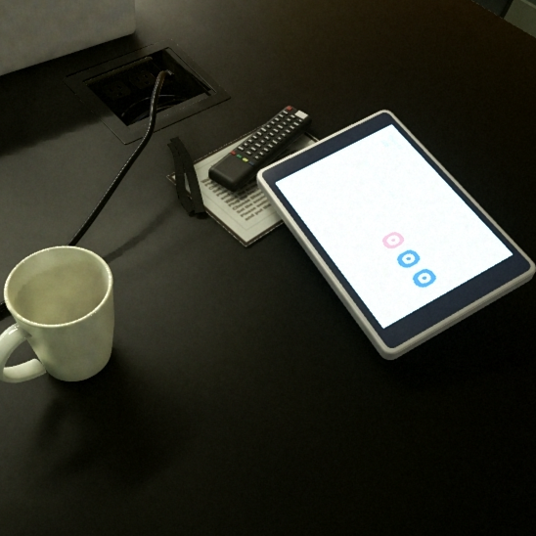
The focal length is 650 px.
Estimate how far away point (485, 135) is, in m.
0.90
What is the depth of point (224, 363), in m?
0.63
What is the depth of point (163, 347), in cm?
62.8
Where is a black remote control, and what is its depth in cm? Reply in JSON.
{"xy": [285, 123], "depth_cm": 82.8}
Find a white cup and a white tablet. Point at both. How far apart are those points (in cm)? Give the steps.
White cup: pixel (63, 306), depth ≈ 59.6 cm
White tablet: pixel (389, 276), depth ≈ 66.2 cm
Difference in the image plane ≈ 30.6 cm
Depth difference = 66.2 - 59.6 = 6.6 cm
Total distance = √(difference in the image plane² + depth difference²) = √(30.6² + 6.6²) = 31.3 cm
